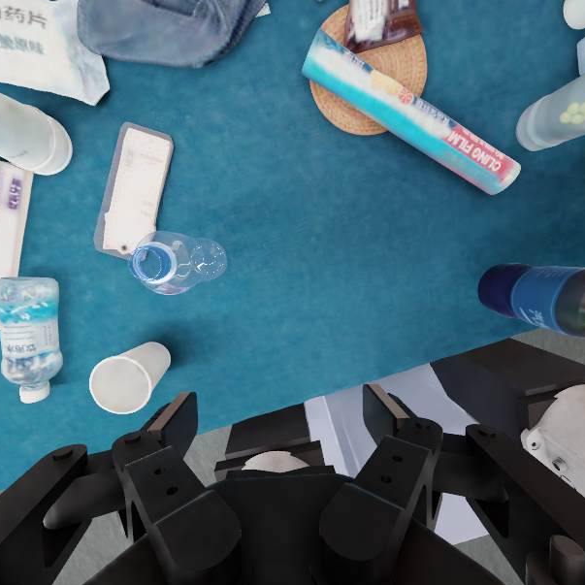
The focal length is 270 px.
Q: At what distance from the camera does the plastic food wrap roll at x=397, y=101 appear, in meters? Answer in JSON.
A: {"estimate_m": 0.323}
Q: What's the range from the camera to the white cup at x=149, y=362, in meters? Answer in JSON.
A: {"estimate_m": 0.331}
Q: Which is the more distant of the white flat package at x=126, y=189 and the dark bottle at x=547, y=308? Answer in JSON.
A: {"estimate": "white flat package"}
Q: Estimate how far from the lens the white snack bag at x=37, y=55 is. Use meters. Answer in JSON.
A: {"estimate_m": 0.293}
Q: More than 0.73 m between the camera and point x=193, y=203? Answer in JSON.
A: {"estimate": false}
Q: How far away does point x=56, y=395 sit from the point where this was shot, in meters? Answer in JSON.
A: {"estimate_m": 0.392}
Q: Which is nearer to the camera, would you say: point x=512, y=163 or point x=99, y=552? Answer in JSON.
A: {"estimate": "point x=512, y=163"}
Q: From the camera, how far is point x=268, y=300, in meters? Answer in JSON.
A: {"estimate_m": 0.392}
